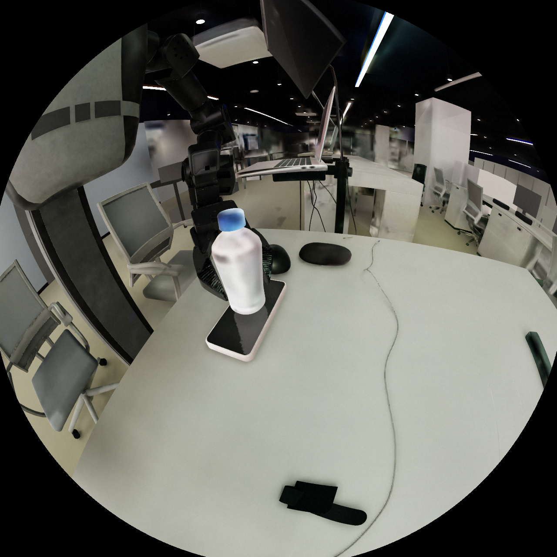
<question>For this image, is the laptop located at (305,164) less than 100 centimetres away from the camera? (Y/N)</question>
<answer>Y</answer>
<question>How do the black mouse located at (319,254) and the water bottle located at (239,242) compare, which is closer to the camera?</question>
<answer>the water bottle</answer>
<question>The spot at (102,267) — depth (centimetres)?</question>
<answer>34.8 centimetres</answer>
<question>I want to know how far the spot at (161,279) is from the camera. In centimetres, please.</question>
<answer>98.9 centimetres</answer>
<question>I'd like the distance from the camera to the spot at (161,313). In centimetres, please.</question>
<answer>134.0 centimetres</answer>
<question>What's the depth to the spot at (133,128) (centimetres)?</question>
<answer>18.3 centimetres</answer>
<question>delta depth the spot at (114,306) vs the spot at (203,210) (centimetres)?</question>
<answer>8.5 centimetres</answer>
